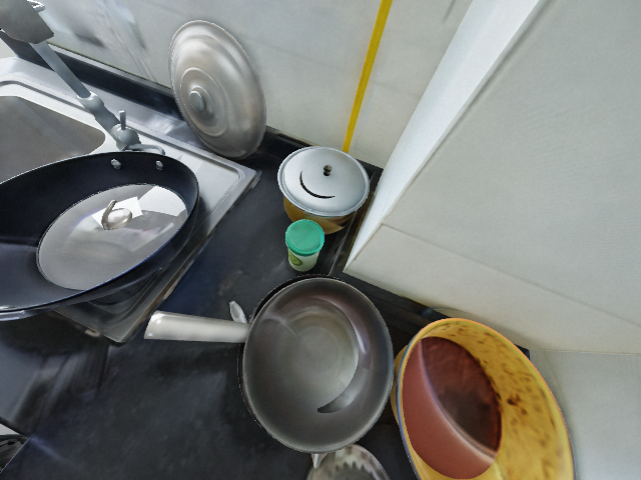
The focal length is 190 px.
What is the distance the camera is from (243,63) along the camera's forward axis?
35.2 cm

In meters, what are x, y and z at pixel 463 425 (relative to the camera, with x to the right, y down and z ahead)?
(0.200, 0.260, 0.273)

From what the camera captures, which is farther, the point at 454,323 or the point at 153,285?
the point at 153,285

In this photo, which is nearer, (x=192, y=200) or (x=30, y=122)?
(x=192, y=200)

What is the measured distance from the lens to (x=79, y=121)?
494 mm

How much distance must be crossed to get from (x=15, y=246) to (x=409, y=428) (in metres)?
0.688

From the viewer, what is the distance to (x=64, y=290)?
0.318m

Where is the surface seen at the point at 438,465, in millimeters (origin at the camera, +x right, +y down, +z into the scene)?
(151, 291, 250)

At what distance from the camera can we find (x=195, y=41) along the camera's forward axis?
348mm

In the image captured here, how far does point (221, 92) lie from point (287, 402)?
523 millimetres

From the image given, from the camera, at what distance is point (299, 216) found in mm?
348

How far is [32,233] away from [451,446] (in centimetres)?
76.1

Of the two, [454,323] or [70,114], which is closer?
[454,323]

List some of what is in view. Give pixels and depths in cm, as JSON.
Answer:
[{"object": "grey tap", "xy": [21, 20], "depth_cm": 27.0}, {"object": "green capped container", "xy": [309, 263], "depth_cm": 34.8}, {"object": "metal pot lid", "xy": [212, 110], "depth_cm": 38.5}, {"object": "black wok", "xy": [23, 297], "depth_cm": 28.2}]

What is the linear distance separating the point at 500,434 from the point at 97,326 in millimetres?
609

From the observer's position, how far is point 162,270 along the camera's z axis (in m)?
0.350

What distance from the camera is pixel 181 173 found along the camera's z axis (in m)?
0.419

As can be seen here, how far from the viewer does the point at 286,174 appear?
346 millimetres
